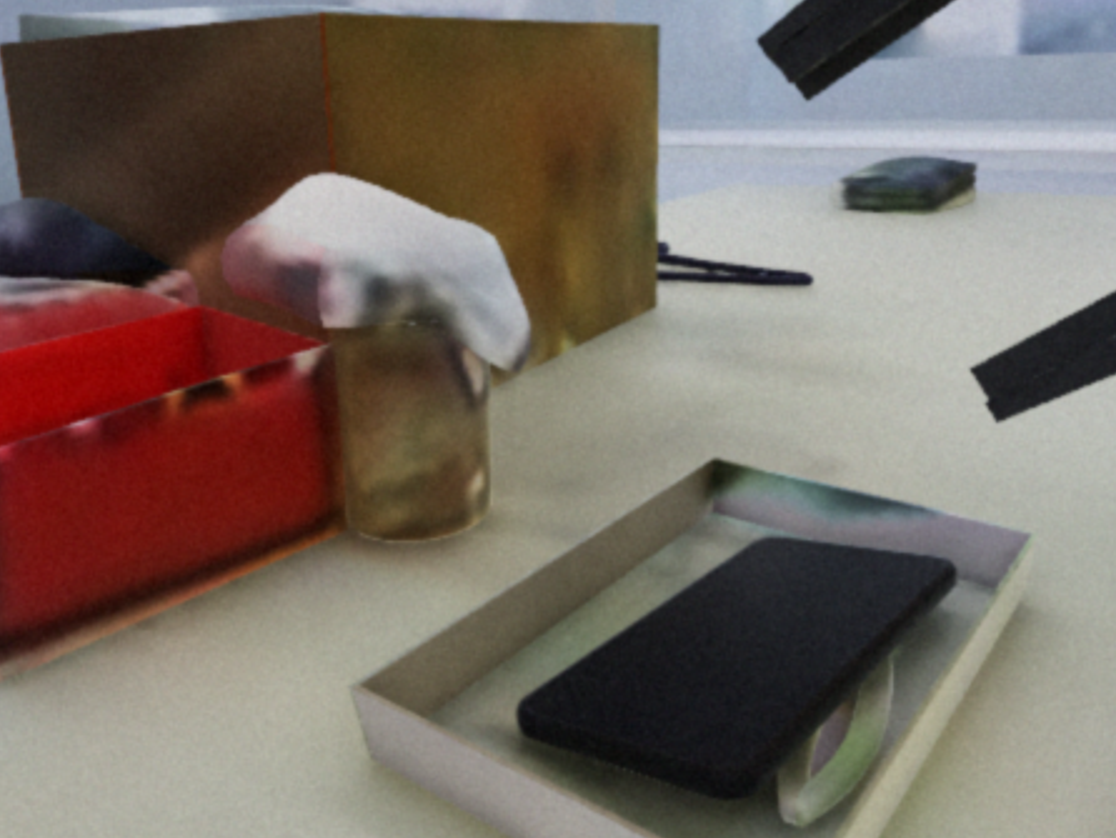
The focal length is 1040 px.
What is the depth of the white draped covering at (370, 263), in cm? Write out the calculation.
Real span ≈ 13.2 cm
Opposite edges: (247, 222), (527, 315)
Apparent span = √((527 − 247)² + (315 − 222)²) = 295 px
Distance from the camera = focal length × real span ÷ apparent span = 1040 × 13.2 ÷ 295 = 46.5 cm
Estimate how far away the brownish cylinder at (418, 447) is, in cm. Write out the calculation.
Real span ≈ 10.1 cm
Opposite edges: (406, 320), (427, 540)
Apparent span = √((427 − 406)² + (540 − 320)²) = 221 px
Distance from the camera = focal length × real span ÷ apparent span = 1040 × 10.1 ÷ 221 = 47.5 cm
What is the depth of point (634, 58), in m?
0.826
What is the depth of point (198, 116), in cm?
58.0
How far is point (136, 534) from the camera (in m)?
0.396
